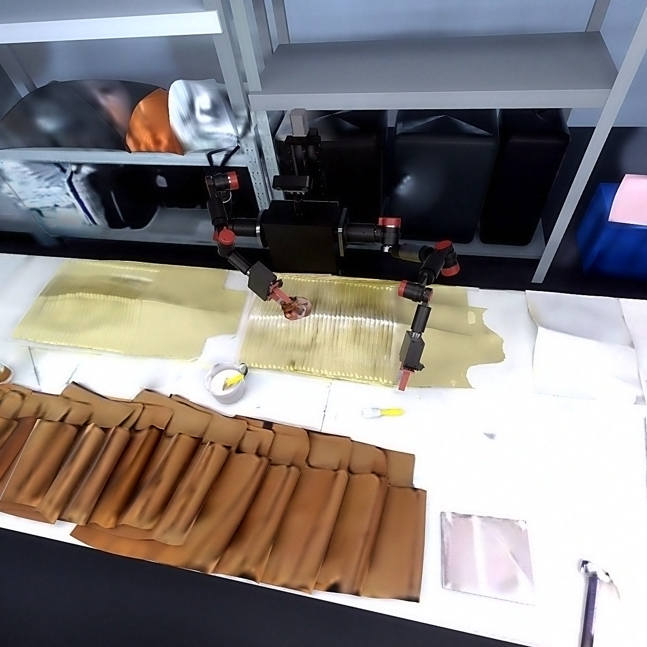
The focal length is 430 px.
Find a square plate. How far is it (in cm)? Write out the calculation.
Location: (502, 543)
Edge pixels: (441, 553), (531, 563)
Size in pixels = √((531 − 441)² + (563 − 553)²) = 91 px
Real size ≈ 23.8 cm
Depth = focal length × real size / size in pixels = 430 × 23.8 / 91 = 112.5 cm
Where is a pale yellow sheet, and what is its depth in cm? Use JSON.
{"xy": [101, 291], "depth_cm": 189.2}
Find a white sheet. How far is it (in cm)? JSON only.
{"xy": [607, 339], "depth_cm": 155.4}
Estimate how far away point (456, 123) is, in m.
2.256
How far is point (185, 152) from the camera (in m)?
2.399
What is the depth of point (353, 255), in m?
2.998
